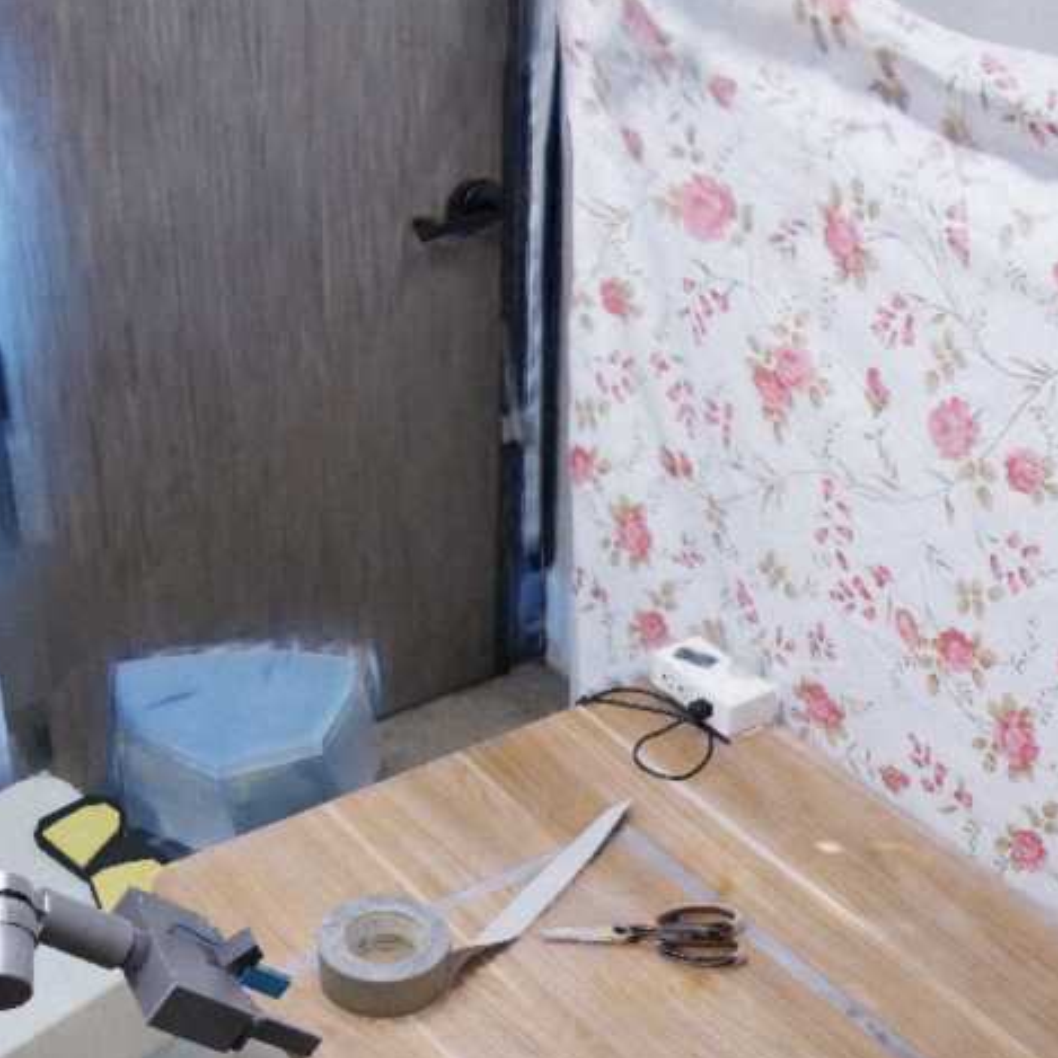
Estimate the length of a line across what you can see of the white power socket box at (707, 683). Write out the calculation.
Real span: about 15.2 cm
Edge pixels: (658, 649), (762, 721)
Span in pixels = sqrt((762 - 658)^2 + (721 - 649)^2) = 126 px
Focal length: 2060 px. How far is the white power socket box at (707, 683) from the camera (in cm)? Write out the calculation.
Distance = focal length * real span / span in pixels = 2060 * 15.2 / 126 = 248.5 cm
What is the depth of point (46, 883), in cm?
320.2
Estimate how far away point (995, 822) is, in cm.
213.5
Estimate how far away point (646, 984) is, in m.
2.02
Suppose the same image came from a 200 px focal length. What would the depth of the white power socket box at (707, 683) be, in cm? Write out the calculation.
Distance = focal length * real span / span in pixels = 200 * 15.2 / 126 = 24.1 cm
